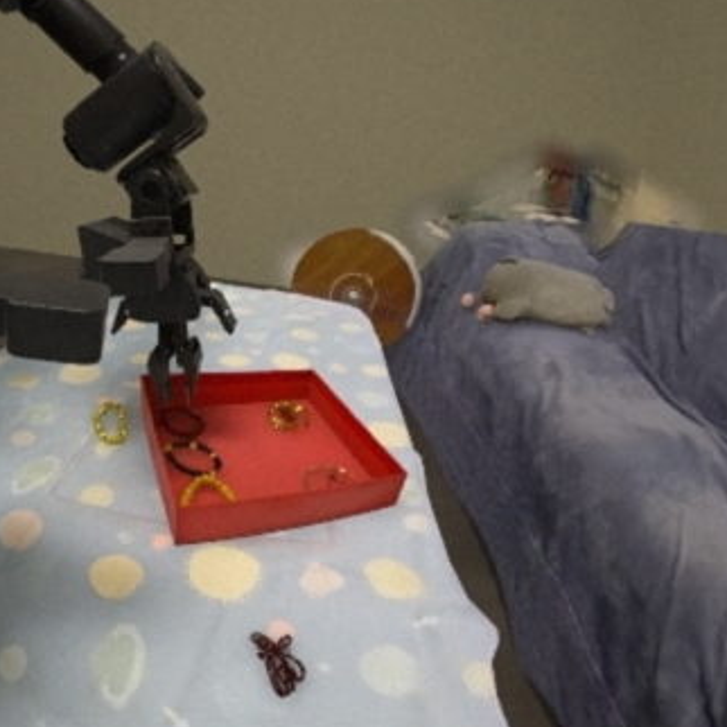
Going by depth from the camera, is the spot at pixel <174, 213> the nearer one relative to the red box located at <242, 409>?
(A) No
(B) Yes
B
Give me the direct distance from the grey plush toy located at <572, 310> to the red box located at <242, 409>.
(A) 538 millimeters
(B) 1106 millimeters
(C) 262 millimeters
B
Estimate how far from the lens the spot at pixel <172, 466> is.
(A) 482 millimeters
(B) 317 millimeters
A
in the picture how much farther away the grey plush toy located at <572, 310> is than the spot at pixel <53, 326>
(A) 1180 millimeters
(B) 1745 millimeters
A
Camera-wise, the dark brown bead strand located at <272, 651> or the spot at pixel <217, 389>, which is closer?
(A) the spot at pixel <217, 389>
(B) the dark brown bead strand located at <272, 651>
B
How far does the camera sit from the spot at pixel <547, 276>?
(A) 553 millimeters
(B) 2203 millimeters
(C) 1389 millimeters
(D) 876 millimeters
C
